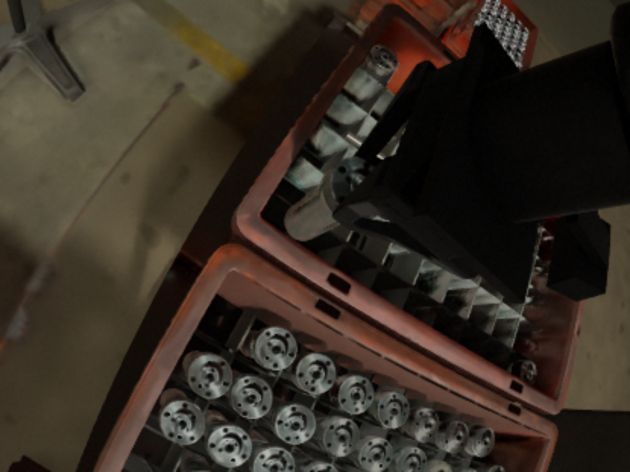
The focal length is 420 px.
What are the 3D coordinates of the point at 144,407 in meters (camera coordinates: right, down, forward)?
(-0.116, 0.115, 0.251)

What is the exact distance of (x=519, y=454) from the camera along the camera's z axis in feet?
1.355

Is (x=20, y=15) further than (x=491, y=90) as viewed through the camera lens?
Yes

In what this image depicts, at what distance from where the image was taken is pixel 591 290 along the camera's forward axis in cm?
17.7

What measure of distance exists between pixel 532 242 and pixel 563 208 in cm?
3.4

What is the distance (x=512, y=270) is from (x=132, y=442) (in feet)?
0.833

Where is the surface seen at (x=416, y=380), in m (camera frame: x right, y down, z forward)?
(0.088, 0.132, 0.355)

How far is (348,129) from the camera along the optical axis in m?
0.479

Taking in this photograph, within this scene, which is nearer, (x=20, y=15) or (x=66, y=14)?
(x=20, y=15)

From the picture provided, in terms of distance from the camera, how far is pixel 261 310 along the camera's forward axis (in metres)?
0.373

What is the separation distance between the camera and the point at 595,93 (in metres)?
0.094

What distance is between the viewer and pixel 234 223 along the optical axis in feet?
1.030

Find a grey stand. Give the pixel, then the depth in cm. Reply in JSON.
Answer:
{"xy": [22, 49], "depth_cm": 102.4}

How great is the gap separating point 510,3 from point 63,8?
1.789 m

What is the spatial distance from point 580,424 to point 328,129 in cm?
53.0

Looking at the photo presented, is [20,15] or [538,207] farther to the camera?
[20,15]

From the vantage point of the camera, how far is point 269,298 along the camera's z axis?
0.319 m

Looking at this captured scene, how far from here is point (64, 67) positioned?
1105mm
